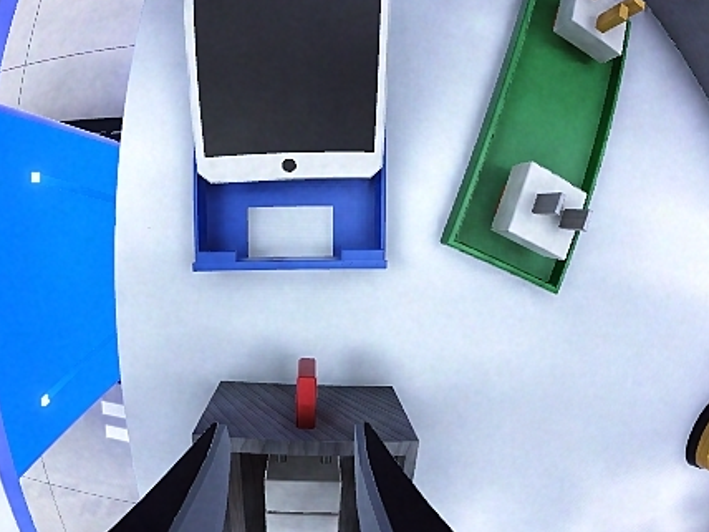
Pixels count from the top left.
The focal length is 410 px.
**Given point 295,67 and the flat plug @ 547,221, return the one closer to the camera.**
point 295,67

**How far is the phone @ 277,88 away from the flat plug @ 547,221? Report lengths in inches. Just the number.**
3.7

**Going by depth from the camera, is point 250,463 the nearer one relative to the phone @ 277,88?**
No.

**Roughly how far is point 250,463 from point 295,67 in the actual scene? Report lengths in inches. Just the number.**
5.6

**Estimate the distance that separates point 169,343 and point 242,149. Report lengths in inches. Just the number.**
3.1

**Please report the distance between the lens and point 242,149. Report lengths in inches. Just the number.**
4.6

